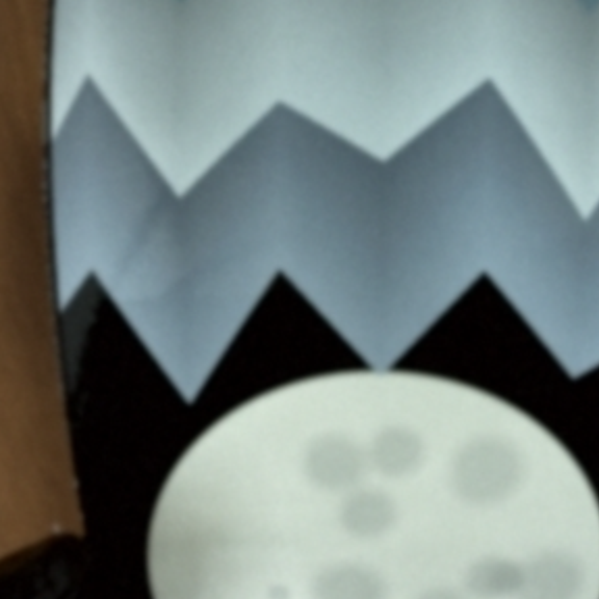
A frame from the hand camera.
How far would I have to move to get from pixel (296, 223) to the phone at (385, 570) in a straight line? Roughly is fine. 4 cm
how far away is the phone at (385, 570) from the camera in this shot
Roughly is fine. 7 cm
What is the depth value of pixel (121, 485)? Roughly is fine. 7 cm
Camera distance of pixel (198, 331)? Roughly is fine. 7 cm
